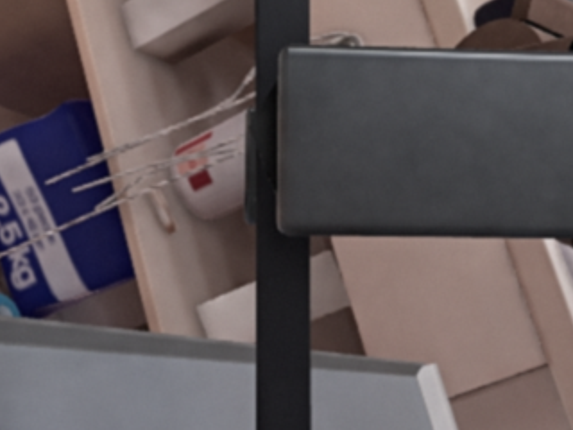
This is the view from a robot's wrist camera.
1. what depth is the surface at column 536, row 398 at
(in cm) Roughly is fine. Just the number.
102
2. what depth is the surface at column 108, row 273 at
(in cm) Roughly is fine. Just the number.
152
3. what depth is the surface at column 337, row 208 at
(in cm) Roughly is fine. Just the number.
15
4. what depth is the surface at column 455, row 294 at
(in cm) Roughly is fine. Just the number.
108
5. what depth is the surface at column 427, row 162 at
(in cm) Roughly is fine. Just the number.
15
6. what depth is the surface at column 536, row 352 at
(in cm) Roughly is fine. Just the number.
103
